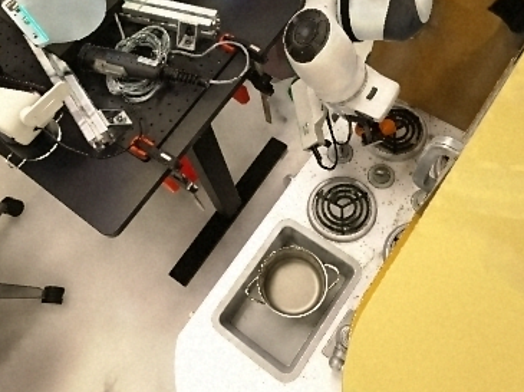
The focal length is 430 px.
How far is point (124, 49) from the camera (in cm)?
82.7
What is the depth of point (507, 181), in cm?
38.7
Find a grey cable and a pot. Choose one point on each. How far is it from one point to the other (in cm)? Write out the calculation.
Grey cable: at (135, 42), depth ≈ 83.1 cm
Pot: at (300, 295), depth ≈ 84.3 cm
Gap in the image plane ≈ 59.2 cm
Depth gap = 84.3 - 83.1 = 1.2 cm
Distance = √(gap in the image plane² + depth gap²) = √(59.2² + 1.2²) = 59.2 cm
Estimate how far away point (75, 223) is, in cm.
151.0
